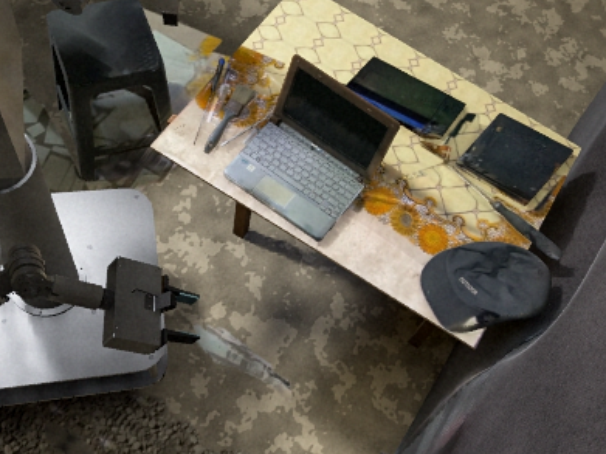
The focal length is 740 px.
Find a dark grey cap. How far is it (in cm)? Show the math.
Pixel: (464, 302)
Edges: (424, 297), (548, 269)
Apparent span = √((548 − 424)² + (297 − 269)²) = 127 px
Real span ≈ 29.1 cm
Distance from the camera = focal length × real span / apparent span = 740 × 29.1 / 127 = 169.6 cm
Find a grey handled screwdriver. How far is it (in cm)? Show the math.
Pixel: (543, 242)
Edges: (448, 165), (560, 257)
Apparent span = √((560 − 448)² + (257 − 165)²) = 145 px
Real span ≈ 33.1 cm
Distance from the camera = focal length × real span / apparent span = 740 × 33.1 / 145 = 168.9 cm
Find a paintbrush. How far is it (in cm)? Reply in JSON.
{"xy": [245, 98], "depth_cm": 169.3}
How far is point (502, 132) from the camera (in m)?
1.774
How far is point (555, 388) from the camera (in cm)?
113.1
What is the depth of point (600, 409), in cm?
95.5
